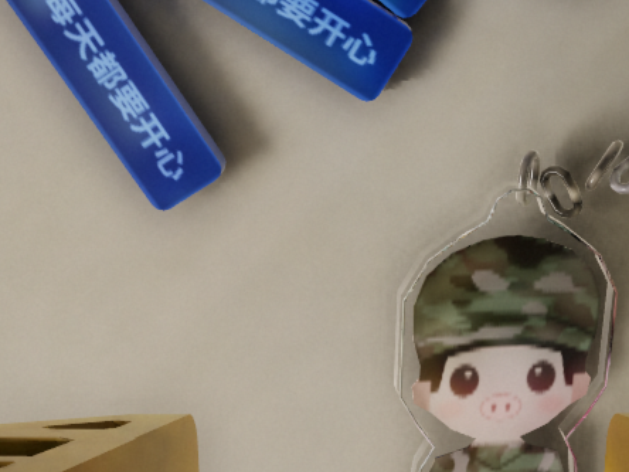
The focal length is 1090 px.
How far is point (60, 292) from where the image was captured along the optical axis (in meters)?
0.123

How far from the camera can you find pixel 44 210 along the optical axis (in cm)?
12.0

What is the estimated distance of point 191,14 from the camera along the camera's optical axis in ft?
0.371

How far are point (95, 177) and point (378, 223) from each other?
0.031 m

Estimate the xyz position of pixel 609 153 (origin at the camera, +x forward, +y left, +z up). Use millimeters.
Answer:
(109, -30, 8)

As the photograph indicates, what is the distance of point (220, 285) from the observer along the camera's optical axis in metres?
0.121

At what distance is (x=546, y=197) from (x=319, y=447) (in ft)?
0.128

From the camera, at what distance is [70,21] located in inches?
4.35

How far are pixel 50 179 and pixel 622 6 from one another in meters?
0.063

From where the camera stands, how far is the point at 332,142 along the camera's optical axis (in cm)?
11.6

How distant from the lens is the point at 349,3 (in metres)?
0.108

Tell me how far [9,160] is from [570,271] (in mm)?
61

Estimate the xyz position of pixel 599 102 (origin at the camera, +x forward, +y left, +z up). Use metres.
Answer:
(0.113, -0.030, 0.014)

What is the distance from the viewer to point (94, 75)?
4.41 inches

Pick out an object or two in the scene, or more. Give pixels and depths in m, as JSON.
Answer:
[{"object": "blue tag", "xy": [170, 175], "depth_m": 0.114}]
